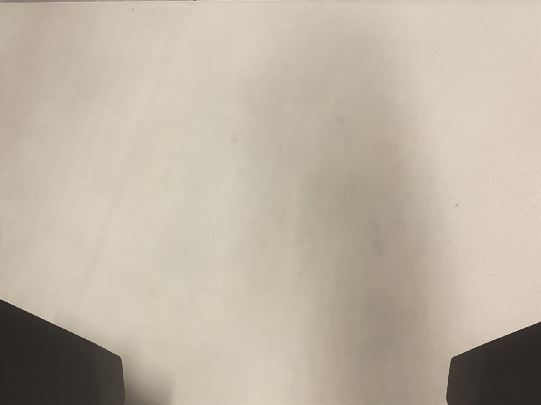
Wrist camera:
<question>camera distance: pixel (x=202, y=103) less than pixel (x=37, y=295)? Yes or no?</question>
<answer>no</answer>
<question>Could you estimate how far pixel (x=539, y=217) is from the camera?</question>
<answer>37.4 centimeters</answer>
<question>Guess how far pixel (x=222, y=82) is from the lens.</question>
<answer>45.9 centimeters</answer>
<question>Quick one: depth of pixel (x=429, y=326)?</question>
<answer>33.0 centimeters</answer>
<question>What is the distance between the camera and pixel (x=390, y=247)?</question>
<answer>36.2 centimeters</answer>
